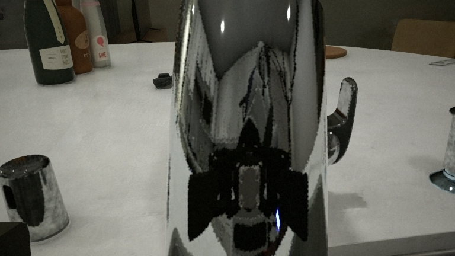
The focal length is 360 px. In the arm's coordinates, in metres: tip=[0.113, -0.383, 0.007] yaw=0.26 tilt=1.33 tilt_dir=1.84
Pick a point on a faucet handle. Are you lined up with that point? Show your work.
Faucet handle: pixel (336, 144)
Going straight down, the gripper lands: below the image
Error right in the image ≈ 0.085 m
Error up in the image ≈ 0.215 m
Image right, in the arm's axes = (cos(yaw), sin(yaw)) = (cos(0.26), sin(0.26)) = (0.966, 0.257)
Image up, in the arm's axes = (-sin(yaw), cos(yaw)) = (-0.257, 0.966)
Move = error right · image right + error up · image up = 0.085 · (0.966, 0.257) + 0.215 · (-0.257, 0.966) = (0.027, 0.230) m
Target = tip + move = (0.113, -0.383) + (0.027, 0.230) = (0.140, -0.153) m
Length of the move = √(0.027² + 0.230²) = 0.232 m
Lined up (within 0.02 m)? 0.232 ≥ 0.02, so no
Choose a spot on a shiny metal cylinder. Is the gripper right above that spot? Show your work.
Shiny metal cylinder: pixel (41, 197)
Going straight down, the gripper lands: below the image
Error right in the image ≈ -0.166 m
Error up in the image ≈ 0.190 m
Image right, in the arm's axes = (cos(yaw), sin(yaw)) = (cos(0.26), sin(0.26)) = (0.966, 0.257)
Image up, in the arm's axes = (-sin(yaw), cos(yaw)) = (-0.257, 0.966)
Move = error right · image right + error up · image up = -0.166 · (0.966, 0.257) + 0.190 · (-0.257, 0.966) = (-0.209, 0.141) m
Target = tip + move = (0.113, -0.383) + (-0.209, 0.141) = (-0.096, -0.242) m
Length of the move = √((-0.209)² + 0.141²) = 0.252 m
Lined up (within 0.02 m)? 0.252 ≥ 0.02, so no
